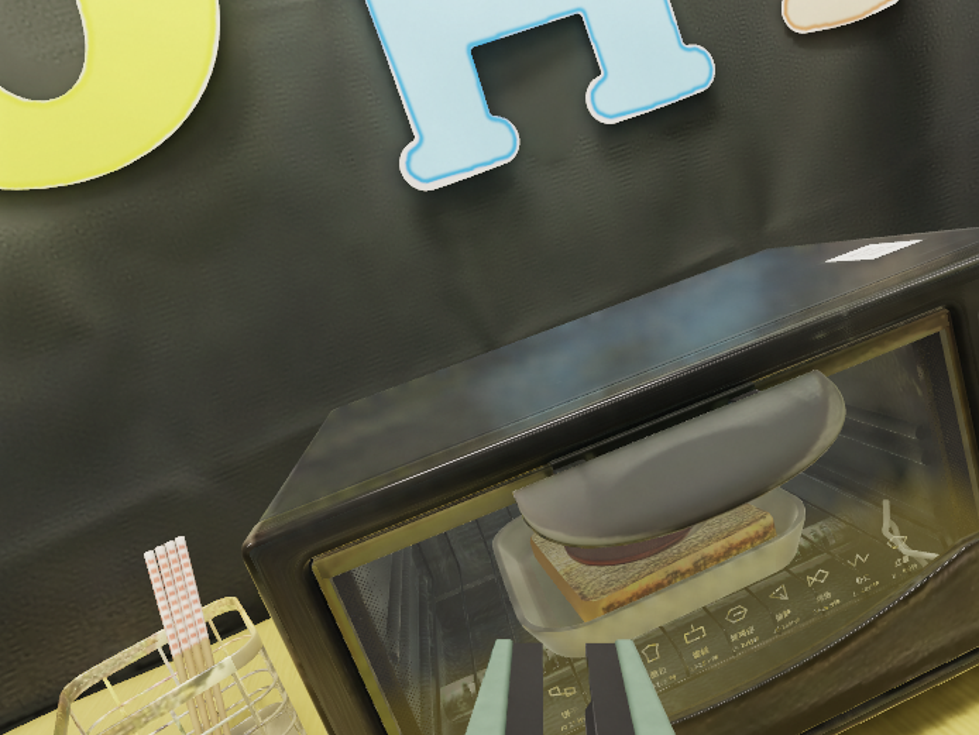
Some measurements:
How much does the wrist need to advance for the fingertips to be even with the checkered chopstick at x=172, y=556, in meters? 0.27
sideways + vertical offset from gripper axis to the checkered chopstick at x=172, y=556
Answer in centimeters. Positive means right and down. (-26, 7)
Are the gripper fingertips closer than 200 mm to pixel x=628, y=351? Yes
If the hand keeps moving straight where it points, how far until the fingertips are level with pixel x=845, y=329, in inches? 4
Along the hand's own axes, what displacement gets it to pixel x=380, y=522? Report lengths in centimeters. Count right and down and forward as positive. (-6, -2, 7)
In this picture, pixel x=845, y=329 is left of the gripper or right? right
